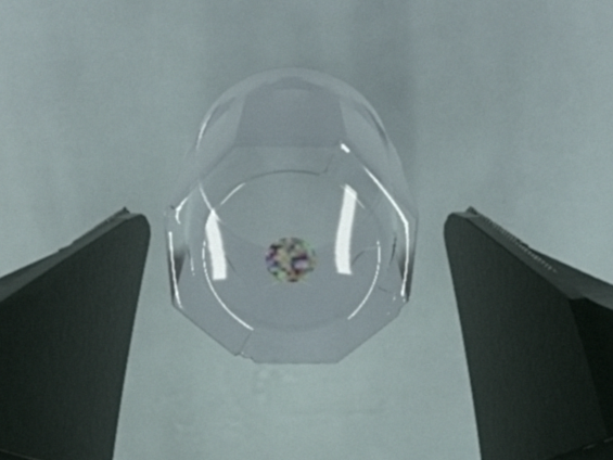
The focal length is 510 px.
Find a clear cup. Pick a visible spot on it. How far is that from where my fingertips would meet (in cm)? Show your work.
Where the fingertips would meet: pixel (294, 201), depth ~ 13.7 cm
Clear cup: pixel (303, 241), depth ~ 12.6 cm
Forward = object depth - fingertip depth = 12.6 - 13.7 = -1.1 cm
Right of the fingertips ~ 0.2 cm
Down from the fingertips ~ 0.9 cm
Total distance = sqrt(forward**2 + right**2 + down**2) = sqrt((-1.1)**2 + 0.2**2 + 0.9**2) = 1.4 cm
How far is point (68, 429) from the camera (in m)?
0.088
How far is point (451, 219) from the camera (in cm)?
13.8
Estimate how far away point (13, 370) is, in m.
0.071
